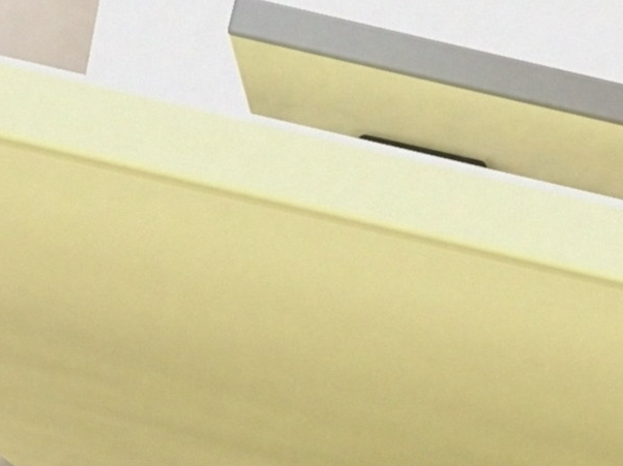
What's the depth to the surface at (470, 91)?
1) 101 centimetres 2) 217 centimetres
2)
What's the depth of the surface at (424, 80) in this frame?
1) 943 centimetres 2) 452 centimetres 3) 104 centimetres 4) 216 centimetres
4)
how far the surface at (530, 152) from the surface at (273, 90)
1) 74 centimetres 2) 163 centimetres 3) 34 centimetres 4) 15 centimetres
4)
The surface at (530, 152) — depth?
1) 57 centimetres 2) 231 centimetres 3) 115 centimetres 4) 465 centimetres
2)
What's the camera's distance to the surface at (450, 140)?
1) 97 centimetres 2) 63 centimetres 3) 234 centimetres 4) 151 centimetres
3)
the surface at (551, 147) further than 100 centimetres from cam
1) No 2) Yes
2)
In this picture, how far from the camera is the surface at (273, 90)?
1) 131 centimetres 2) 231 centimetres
2)
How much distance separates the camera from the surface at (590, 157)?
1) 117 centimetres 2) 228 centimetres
2)
